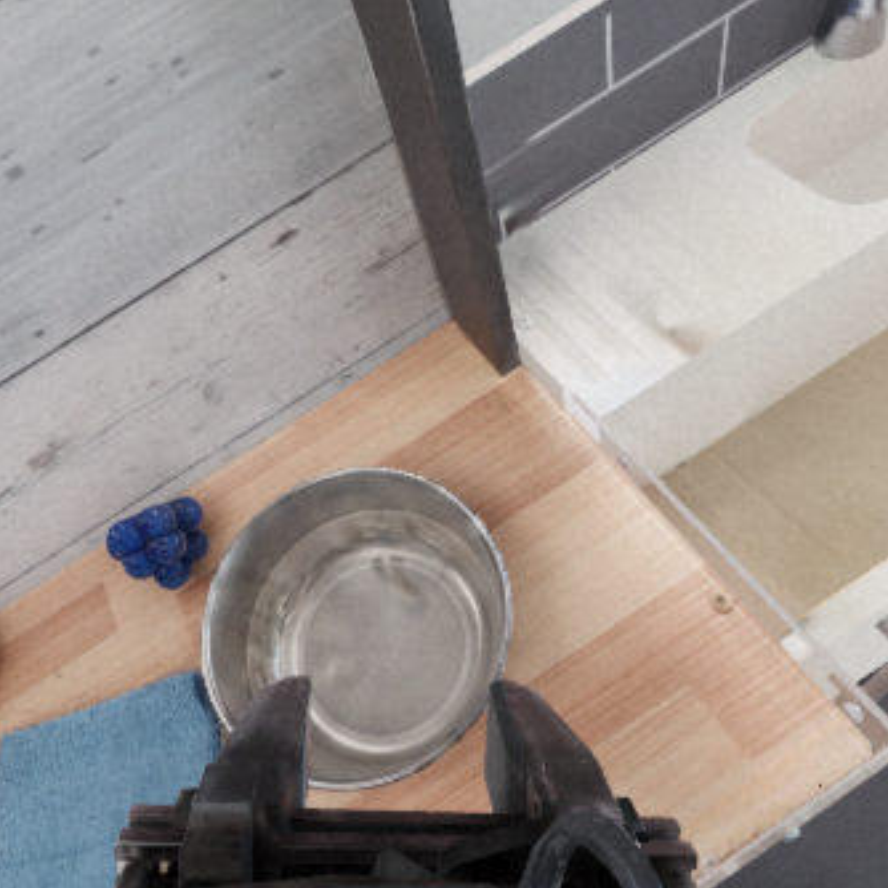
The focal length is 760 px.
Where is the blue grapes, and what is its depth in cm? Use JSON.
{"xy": [147, 535], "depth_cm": 33.8}
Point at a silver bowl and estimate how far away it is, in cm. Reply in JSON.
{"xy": [344, 615], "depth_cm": 32.9}
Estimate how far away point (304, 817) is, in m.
0.137
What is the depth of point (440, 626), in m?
0.314
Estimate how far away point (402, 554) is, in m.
0.335
